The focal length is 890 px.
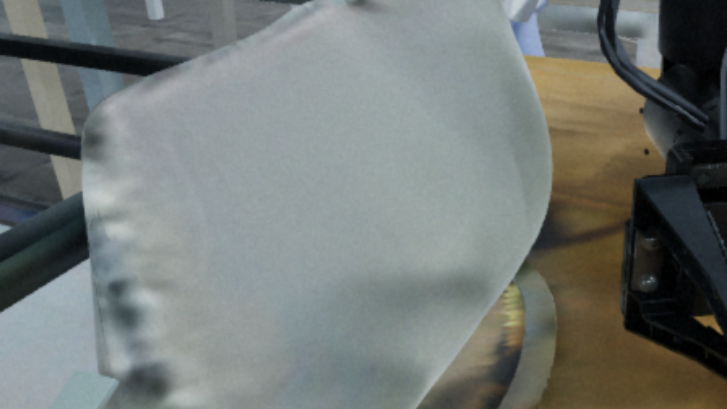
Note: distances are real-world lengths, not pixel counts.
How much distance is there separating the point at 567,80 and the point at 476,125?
1.343 ft

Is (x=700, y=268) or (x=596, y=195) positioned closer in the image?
(x=700, y=268)

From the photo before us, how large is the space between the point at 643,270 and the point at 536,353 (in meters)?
0.10

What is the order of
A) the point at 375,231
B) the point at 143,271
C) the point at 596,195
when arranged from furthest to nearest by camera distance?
the point at 596,195
the point at 375,231
the point at 143,271

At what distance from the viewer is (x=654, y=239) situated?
31.7cm

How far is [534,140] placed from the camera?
446 mm

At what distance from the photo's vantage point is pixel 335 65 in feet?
1.22

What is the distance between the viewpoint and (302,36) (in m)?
0.37

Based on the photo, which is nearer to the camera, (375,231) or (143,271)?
(143,271)

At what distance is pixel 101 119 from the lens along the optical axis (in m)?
0.27

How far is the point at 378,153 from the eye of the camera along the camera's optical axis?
0.36 meters

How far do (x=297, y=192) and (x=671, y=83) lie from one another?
0.679 ft

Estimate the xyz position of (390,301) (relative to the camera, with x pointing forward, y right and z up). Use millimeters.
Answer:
(338, 10, -37)

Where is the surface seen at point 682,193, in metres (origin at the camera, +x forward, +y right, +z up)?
(0.307, 0.113, 0.004)

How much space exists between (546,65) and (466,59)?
16.74 inches

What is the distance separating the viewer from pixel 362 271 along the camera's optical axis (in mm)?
331

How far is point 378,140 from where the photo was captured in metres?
0.37
